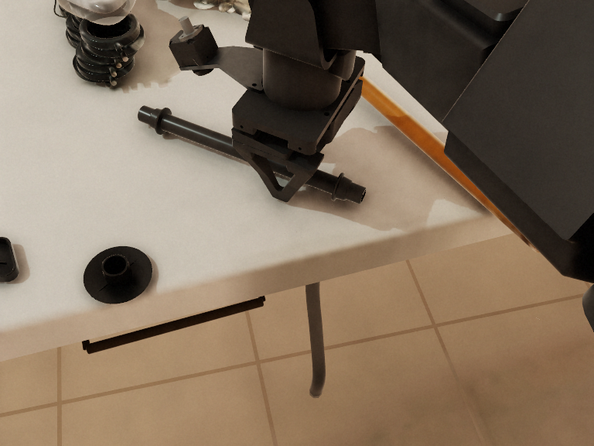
The distance between the lens and the black rod seen at (x=192, y=129) is 51.9cm.
Comparing how far the spot at (x=18, y=312) and the spot at (x=305, y=214) are from the camera, the nearer is the spot at (x=18, y=312).
Judging by eye, the black round cap seen at (x=109, y=277) is 43.1cm from the camera.
The black round cap seen at (x=109, y=277) and the spot at (x=104, y=296) sit about 1.5cm from each other.
When the spot at (x=277, y=43) and the spot at (x=104, y=296) are compared by distance to the camera, the closer is the spot at (x=277, y=43).
